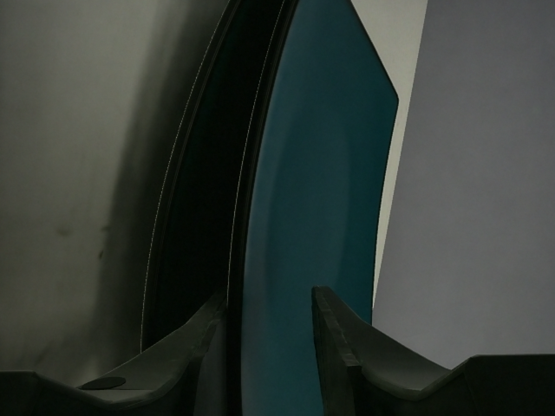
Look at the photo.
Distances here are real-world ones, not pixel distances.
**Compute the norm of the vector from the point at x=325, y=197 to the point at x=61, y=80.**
Roughly 0.135 m

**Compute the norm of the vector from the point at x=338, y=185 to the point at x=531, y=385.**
Roughly 0.206 m

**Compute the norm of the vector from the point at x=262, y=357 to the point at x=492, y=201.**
Roughly 0.330 m

